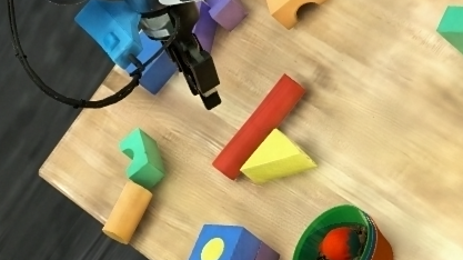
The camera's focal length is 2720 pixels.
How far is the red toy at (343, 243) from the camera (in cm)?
330.8
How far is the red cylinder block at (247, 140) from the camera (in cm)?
355.7
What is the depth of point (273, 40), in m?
3.68
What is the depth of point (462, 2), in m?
3.46
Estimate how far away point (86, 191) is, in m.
3.80
